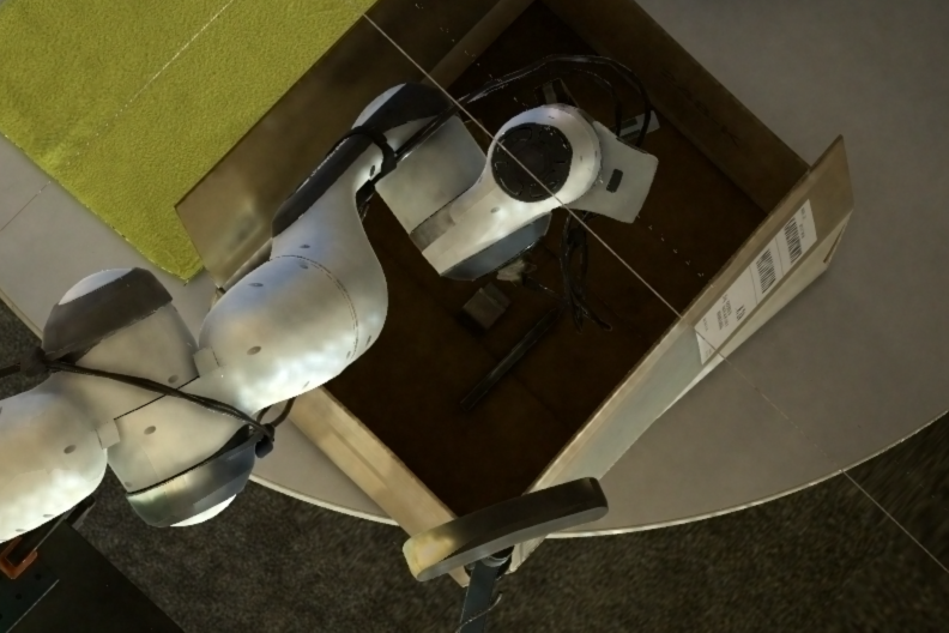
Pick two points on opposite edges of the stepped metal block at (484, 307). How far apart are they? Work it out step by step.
Physical size ≈ 4.8 cm
Edges: (468, 326), (500, 290)
Size in pixels = √((500 − 468)² + (326 − 290)²) = 48 px
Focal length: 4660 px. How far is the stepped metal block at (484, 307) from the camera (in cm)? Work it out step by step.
Depth = focal length × physical size ÷ size in pixels = 4660 × 4.8 ÷ 48 = 466.0 cm
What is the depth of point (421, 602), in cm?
513.9
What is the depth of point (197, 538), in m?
5.139
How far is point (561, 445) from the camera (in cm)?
443.7
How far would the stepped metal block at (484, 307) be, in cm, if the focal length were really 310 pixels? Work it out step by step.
Depth = focal length × physical size ÷ size in pixels = 310 × 4.8 ÷ 48 = 31.0 cm
